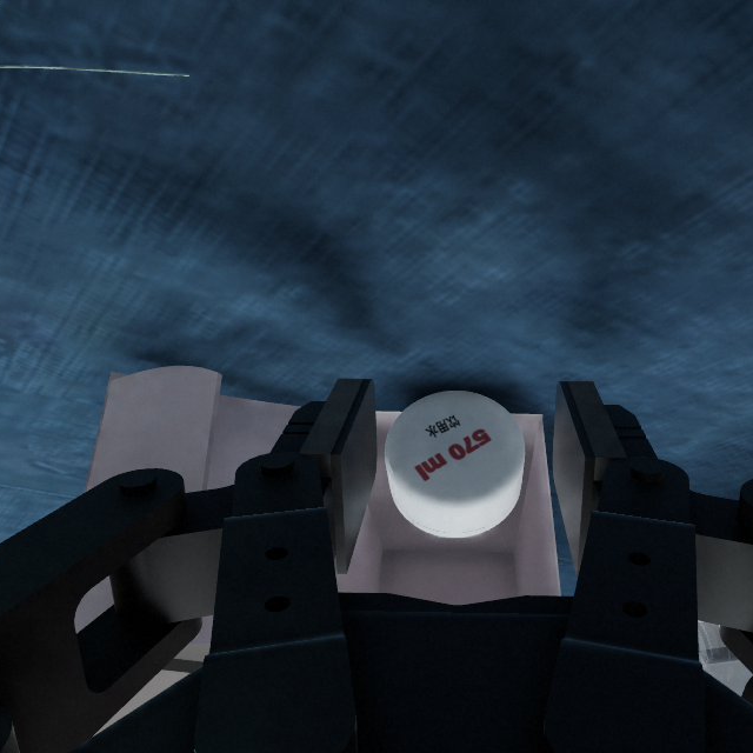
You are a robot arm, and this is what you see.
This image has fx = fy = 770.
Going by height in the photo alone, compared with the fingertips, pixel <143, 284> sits higher.
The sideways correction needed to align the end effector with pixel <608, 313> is 0.030 m to the right.
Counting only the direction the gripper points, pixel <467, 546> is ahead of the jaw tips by 0.125 m.
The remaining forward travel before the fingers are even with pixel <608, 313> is 0.015 m.
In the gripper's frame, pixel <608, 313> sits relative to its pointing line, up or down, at 0.021 m up.
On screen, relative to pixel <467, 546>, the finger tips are higher.
